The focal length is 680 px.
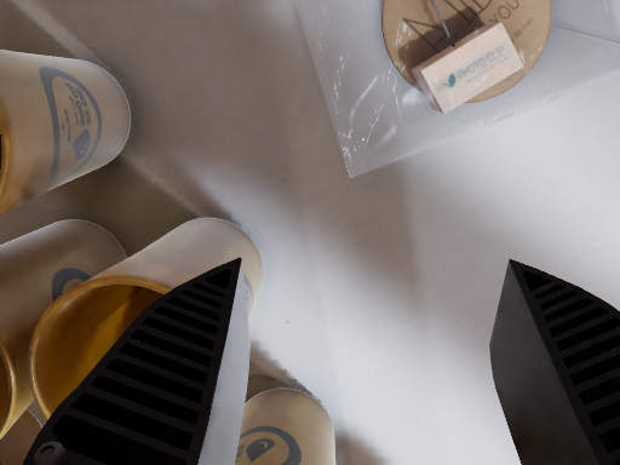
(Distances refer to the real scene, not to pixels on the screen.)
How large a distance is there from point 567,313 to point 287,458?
7.99 inches

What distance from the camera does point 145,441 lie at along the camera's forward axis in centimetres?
9.2

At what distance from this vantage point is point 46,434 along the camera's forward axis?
0.093 metres

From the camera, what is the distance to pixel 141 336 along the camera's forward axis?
0.109m

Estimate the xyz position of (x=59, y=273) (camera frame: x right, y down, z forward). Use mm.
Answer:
(-104, 17, 280)

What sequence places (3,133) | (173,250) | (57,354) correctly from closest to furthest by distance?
(3,133)
(57,354)
(173,250)

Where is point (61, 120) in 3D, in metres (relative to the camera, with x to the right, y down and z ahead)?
(-0.092, -0.041, 0.250)

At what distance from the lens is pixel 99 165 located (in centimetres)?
32.3

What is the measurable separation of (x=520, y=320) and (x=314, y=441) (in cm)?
22.0

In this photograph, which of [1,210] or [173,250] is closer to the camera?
[1,210]

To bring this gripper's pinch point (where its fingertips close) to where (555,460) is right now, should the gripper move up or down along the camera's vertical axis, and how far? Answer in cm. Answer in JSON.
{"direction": "down", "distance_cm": 2.2}

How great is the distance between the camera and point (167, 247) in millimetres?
268

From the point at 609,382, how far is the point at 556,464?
15 millimetres

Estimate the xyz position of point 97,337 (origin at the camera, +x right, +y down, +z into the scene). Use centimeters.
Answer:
(-8.5, 4.2, 26.9)

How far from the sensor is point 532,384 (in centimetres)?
11.2

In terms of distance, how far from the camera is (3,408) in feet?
0.860

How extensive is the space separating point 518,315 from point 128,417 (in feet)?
0.219

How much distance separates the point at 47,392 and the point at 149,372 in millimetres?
146

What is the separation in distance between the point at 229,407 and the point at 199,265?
0.483 ft

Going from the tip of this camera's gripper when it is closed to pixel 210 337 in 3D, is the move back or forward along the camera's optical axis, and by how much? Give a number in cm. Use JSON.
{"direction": "back", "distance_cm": 2.7}

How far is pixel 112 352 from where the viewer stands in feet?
0.343

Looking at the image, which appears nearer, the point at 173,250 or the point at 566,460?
the point at 566,460

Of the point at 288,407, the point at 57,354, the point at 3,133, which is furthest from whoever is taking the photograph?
the point at 288,407

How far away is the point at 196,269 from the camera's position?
0.818 feet

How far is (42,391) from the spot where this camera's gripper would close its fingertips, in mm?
143

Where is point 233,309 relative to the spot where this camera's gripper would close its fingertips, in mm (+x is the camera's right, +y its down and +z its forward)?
(-25, 0, -21)

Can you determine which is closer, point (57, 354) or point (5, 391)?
point (57, 354)
